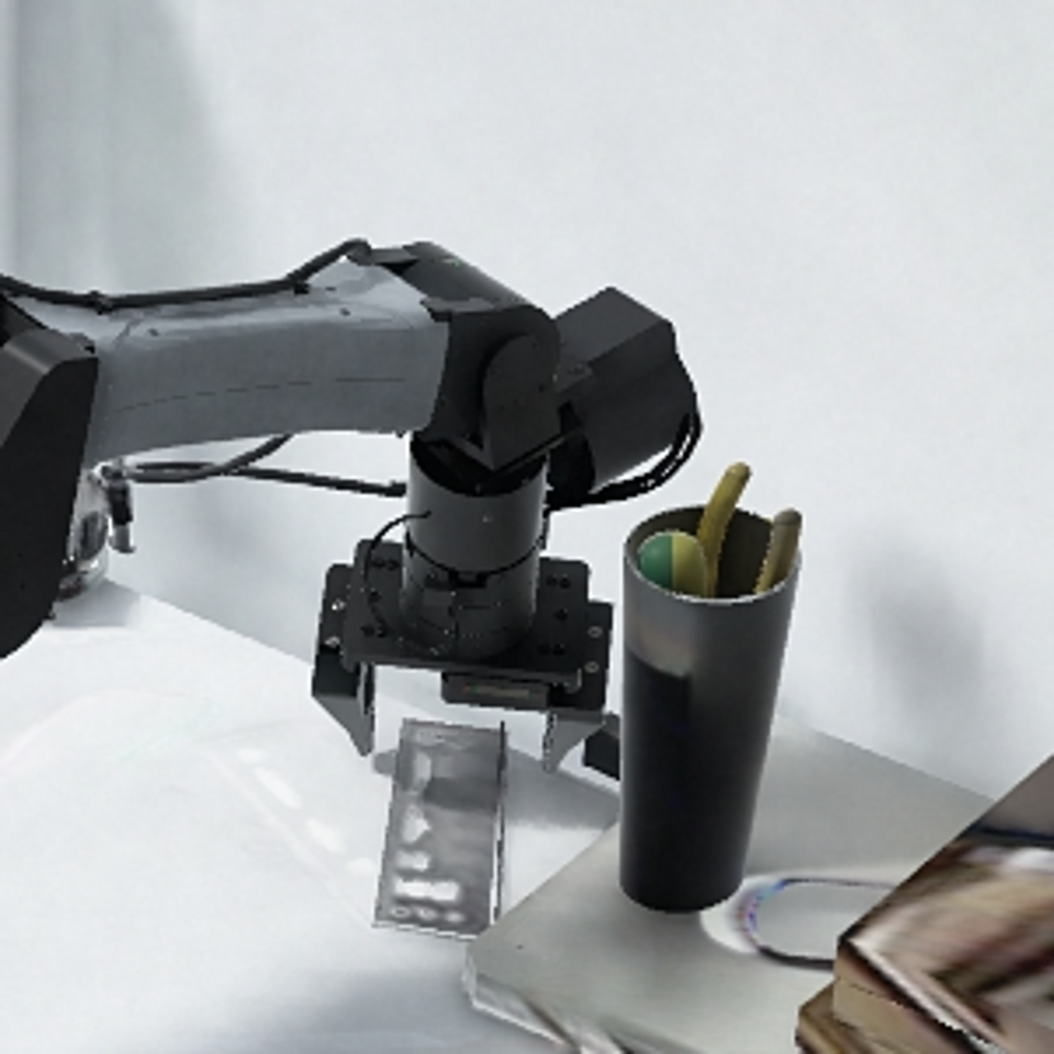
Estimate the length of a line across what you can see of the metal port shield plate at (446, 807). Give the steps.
True size ≈ 5.2 cm
Edge pixels: (389, 818), (503, 835)
Apparent size = √((503 − 389)² + (835 − 818)²) = 115 px
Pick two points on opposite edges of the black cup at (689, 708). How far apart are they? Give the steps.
True size ≈ 6.3 cm
Edge pixels: (620, 707), (773, 711)
Apparent size = √((773 − 620)² + (711 − 707)²) = 153 px
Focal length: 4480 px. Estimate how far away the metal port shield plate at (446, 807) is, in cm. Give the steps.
Depth = focal length × true size / apparent size = 4480 × 5.2 / 115 = 202.6 cm
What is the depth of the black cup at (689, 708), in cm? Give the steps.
Depth = focal length × true size / apparent size = 4480 × 6.3 / 153 = 184.5 cm
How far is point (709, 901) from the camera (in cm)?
189.9
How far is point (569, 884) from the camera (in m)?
1.91
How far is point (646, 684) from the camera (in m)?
1.83
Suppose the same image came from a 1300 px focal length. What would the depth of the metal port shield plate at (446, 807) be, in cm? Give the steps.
Depth = focal length × true size / apparent size = 1300 × 5.2 / 115 = 58.8 cm
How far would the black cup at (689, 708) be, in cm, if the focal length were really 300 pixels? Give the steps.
Depth = focal length × true size / apparent size = 300 × 6.3 / 153 = 12.4 cm
